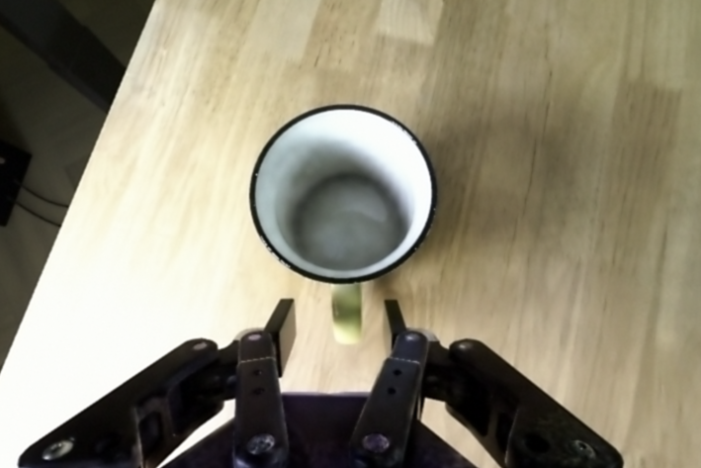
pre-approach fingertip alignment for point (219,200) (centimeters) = left 9.7; up 4.6
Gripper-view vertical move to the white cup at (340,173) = up
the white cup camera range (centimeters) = 25.7
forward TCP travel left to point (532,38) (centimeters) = 16.2
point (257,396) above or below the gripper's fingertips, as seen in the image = below
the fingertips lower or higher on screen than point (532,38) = lower
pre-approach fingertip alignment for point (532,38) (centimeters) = right 15.5; up 17.3
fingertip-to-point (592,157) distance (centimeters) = 23.8
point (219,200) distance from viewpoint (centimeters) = 26.9
